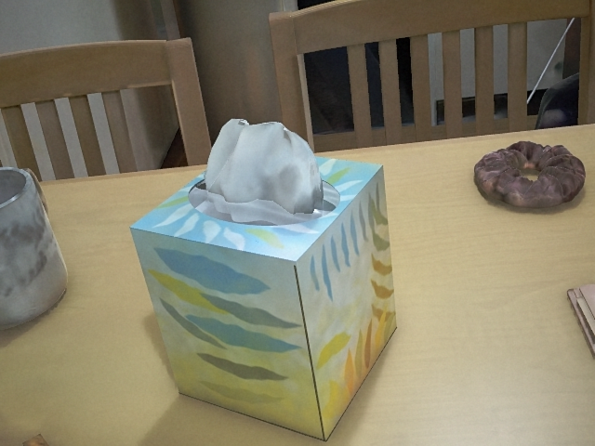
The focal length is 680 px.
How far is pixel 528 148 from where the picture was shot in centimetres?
65.1

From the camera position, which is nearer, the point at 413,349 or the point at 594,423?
the point at 594,423

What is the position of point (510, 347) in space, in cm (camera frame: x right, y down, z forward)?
(14.1, 8.2, 44.7)

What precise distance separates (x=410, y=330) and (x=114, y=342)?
0.217 meters

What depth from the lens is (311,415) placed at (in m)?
0.392

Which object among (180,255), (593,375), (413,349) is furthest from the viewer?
(413,349)

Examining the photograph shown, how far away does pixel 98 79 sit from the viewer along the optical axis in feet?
2.917

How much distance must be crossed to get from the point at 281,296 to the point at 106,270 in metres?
0.286

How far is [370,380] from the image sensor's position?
17.17 inches

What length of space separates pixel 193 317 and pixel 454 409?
165 mm

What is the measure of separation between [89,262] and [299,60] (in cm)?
134.8

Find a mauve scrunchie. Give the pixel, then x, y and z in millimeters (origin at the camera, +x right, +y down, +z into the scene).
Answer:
[503,167], at (191, -51, 628)

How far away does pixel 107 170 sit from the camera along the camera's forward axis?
6.146 feet

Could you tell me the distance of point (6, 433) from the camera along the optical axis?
0.435 meters

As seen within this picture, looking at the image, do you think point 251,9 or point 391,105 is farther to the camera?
point 251,9

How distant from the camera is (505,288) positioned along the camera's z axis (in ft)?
1.646

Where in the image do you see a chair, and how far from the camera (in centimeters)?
(28, 73), 88.4 centimeters

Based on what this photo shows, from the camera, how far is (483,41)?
3.142 feet

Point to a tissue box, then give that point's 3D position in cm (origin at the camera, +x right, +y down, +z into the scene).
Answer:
(318, 326), at (1.1, 5.6, 36.8)

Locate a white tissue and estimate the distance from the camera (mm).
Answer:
(275, 163), 378 mm

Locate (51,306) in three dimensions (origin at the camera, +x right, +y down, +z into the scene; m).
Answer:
(-0.202, 0.068, 0.554)
